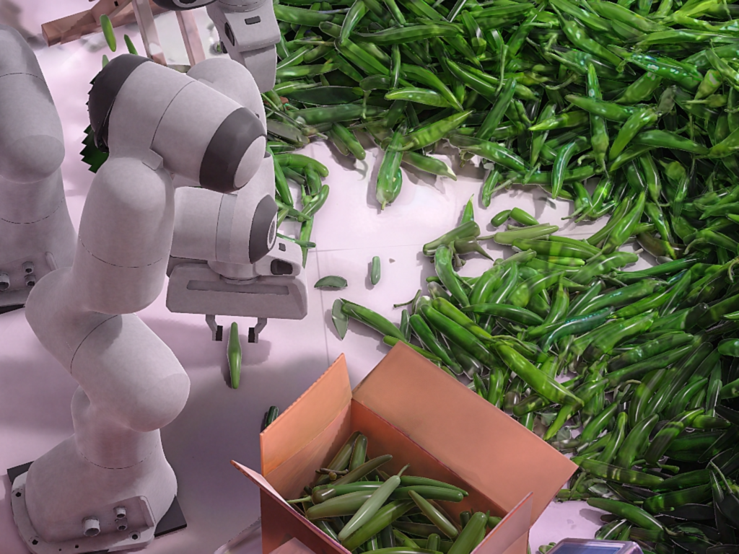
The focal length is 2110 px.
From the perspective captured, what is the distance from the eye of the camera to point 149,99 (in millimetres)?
2426

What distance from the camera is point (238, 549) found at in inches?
107.79

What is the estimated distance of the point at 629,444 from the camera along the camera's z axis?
2904mm

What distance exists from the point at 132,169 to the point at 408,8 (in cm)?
99.4

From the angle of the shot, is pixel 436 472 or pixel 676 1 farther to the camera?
pixel 676 1

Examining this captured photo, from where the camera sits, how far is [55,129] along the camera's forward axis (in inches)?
110.44

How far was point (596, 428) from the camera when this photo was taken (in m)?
2.951

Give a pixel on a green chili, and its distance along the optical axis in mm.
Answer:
(234, 367), 3004 mm

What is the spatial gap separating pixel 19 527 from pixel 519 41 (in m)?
1.080

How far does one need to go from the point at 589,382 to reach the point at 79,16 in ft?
3.454

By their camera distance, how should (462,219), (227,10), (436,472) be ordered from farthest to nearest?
(462,219) → (227,10) → (436,472)

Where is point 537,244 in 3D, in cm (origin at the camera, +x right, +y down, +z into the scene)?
(24.8, -4.8, 313.1)

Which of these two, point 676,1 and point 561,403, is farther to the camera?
point 676,1

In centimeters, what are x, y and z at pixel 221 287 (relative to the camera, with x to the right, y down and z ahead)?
(-20.7, 1.5, 296.7)

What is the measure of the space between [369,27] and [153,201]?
967mm

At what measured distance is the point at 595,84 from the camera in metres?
3.225

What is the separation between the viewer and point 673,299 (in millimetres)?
3094

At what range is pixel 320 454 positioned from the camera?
2640mm
